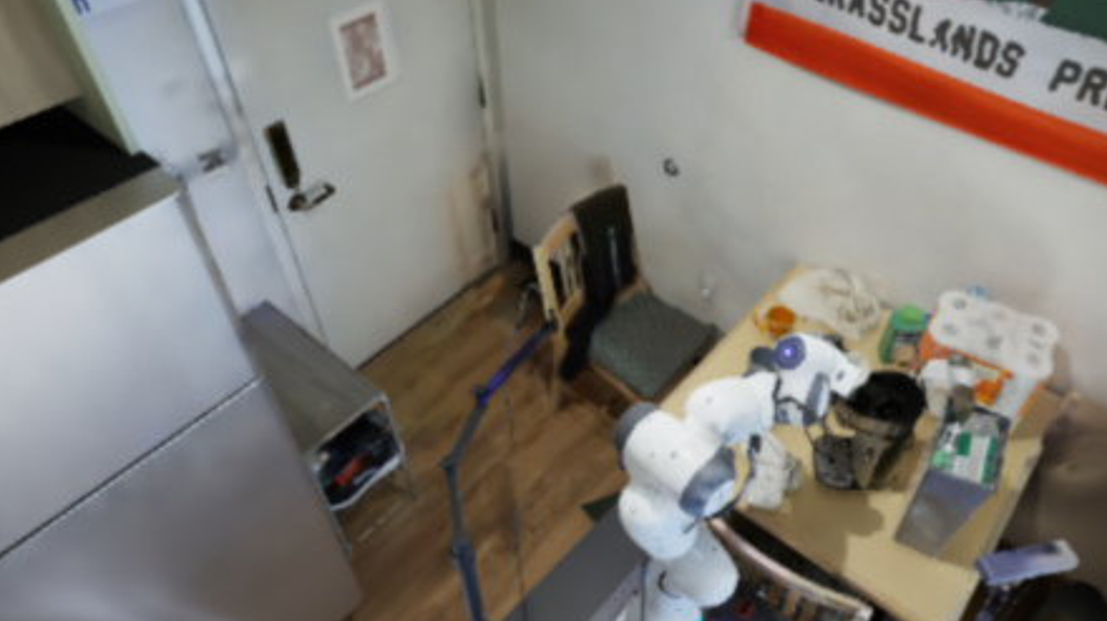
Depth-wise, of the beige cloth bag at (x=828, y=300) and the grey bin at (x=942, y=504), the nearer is the grey bin.
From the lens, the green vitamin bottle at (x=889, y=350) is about 2.33 metres away.
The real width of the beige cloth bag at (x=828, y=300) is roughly 0.26 metres.
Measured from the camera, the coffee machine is 1.94 metres away.
